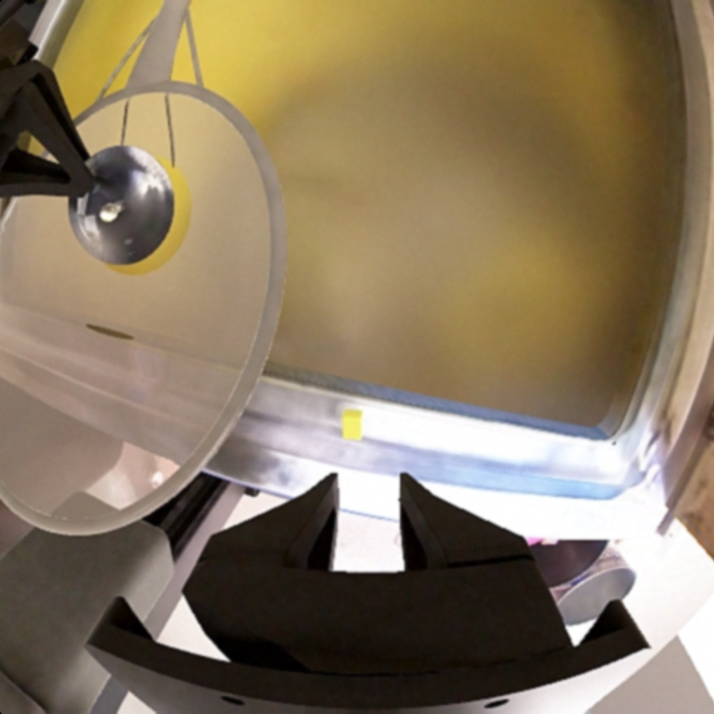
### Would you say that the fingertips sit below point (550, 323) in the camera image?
Yes.

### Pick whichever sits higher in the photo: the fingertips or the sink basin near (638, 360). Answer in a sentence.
In the photo, the sink basin near (638, 360) appears higher than the fingertips.

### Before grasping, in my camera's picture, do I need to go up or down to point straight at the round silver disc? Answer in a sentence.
Shift up.

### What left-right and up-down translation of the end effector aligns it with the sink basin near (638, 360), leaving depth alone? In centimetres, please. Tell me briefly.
Just 16.3 cm to the right and 3.9 cm up.

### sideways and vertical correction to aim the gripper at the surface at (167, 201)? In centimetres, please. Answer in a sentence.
Jog 11.8 cm to the left and 12.9 cm up.

